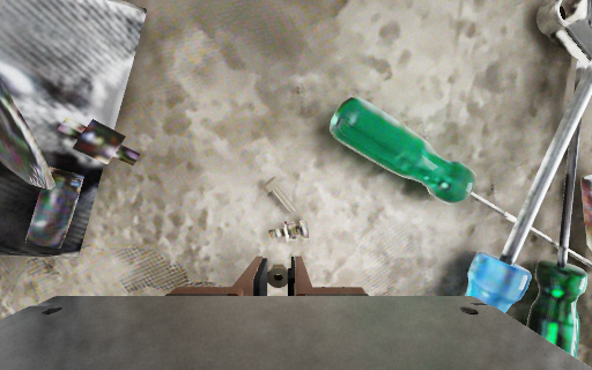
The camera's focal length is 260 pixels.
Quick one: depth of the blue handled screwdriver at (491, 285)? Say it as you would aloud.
Sixteen centimetres.

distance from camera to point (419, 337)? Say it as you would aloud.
Six centimetres.

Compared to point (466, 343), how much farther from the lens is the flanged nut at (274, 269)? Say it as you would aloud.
Ten centimetres.

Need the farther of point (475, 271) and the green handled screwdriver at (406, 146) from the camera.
Point (475, 271).

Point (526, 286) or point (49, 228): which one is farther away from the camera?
Point (526, 286).

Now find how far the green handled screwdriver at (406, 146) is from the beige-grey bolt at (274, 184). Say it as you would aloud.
Eight centimetres.

